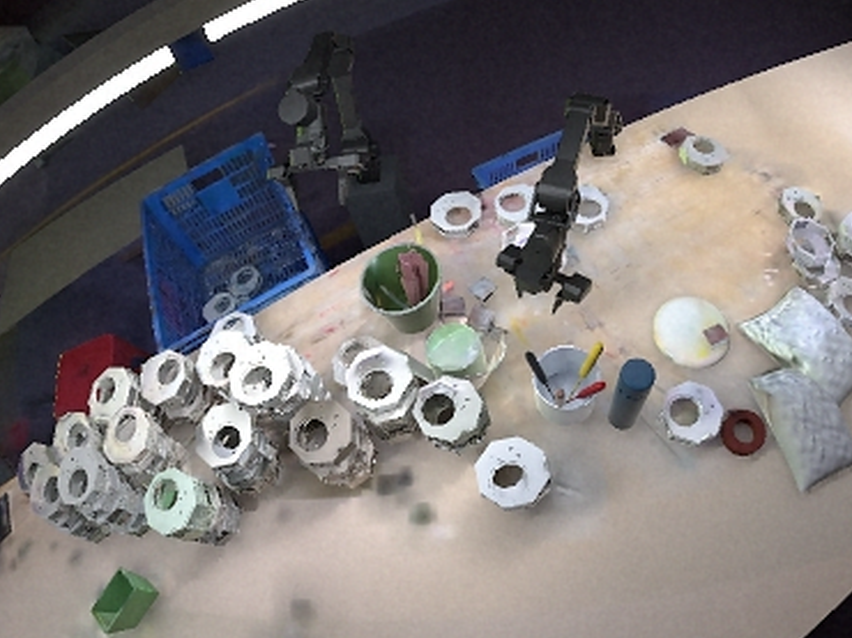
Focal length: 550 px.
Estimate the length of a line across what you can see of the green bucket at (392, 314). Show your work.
True size ≈ 18.2 cm
Opposite edges: (372, 255), (439, 311)
Size in pixels = √((439 - 372)² + (311 - 255)²) = 87 px
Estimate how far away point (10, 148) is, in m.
0.338
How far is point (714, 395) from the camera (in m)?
1.004
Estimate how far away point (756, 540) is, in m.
0.904
